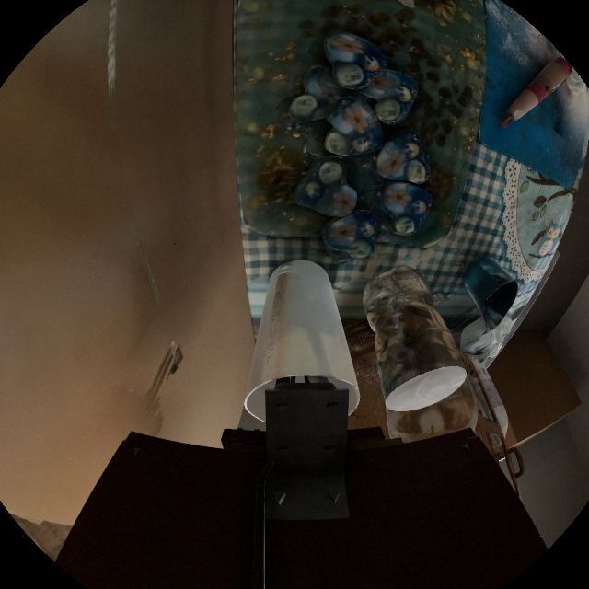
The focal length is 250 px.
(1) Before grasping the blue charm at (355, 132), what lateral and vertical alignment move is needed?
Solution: 4.2 centimetres to the right and 17.6 centimetres up, then it's aligned.
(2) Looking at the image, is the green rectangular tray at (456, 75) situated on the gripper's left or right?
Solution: Right, judging by the image.
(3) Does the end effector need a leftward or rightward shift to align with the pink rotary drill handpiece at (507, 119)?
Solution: right
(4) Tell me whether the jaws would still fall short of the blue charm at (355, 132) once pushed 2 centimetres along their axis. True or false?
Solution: true
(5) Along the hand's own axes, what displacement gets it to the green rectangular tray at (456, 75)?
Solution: The fingertips will meet the green rectangular tray at (456, 75) after a gripper-frame move of 13.0 centimetres to the right, 24.5 centimetres up and 1.6 centimetres forward.
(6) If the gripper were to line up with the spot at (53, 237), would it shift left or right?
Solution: Easy: left.
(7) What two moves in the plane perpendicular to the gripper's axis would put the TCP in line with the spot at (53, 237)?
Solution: To line the gripper up with the spot at (53, 237) in its own frame, it should move 28.0 centimetres to the left and 11.4 centimetres up.
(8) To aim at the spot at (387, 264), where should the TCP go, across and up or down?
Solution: Correction is 9.3 centimetres to the right and 6.3 centimetres up.
